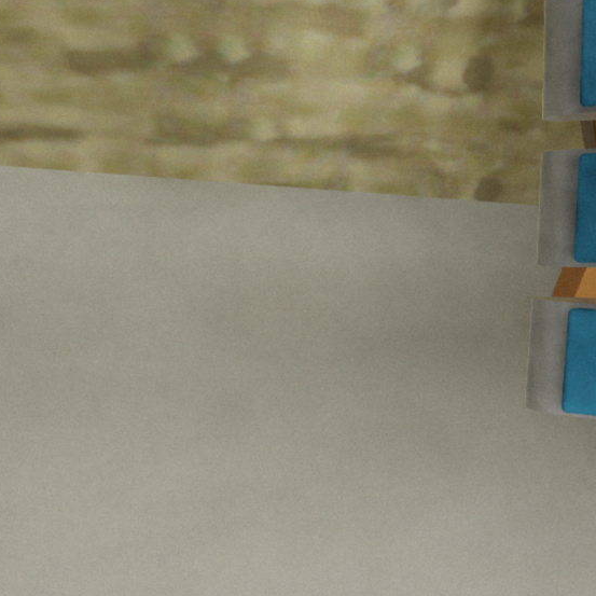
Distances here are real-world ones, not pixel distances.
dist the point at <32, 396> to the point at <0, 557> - 21.3 centimeters
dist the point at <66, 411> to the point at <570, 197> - 68.8 centimeters
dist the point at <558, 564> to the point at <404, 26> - 86.0 centimeters
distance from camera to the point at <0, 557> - 57.8 centimeters
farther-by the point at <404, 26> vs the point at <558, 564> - 49.8 centimeters
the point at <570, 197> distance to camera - 14.0 centimeters
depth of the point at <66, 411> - 74.0 centimeters
